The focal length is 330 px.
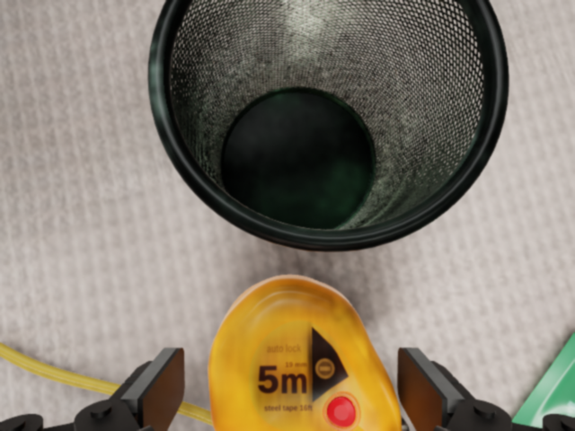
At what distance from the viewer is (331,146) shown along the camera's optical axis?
168 millimetres

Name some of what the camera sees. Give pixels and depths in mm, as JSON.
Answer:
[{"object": "black mesh pen holder", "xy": [316, 152], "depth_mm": 167}]

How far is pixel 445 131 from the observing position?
9.9cm

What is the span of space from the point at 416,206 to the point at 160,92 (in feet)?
0.210

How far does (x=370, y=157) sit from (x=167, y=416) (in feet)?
0.462

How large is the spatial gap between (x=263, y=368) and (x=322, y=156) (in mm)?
102

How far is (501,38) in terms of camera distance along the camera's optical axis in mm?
77

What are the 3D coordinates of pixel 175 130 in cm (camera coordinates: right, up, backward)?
(-2.6, 1.9, -7.5)

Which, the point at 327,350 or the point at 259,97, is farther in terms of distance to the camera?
the point at 259,97

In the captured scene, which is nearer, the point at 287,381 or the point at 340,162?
the point at 287,381

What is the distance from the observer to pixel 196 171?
73mm

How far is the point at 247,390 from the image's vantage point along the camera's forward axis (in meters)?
0.124

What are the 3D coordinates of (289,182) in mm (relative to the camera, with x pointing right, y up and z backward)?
(1, 17, -166)

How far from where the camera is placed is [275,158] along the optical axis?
0.548ft

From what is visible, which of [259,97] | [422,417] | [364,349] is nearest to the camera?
[422,417]

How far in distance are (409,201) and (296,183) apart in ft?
0.248

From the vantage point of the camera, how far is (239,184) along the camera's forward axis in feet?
0.543

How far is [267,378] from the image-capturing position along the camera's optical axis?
124 millimetres
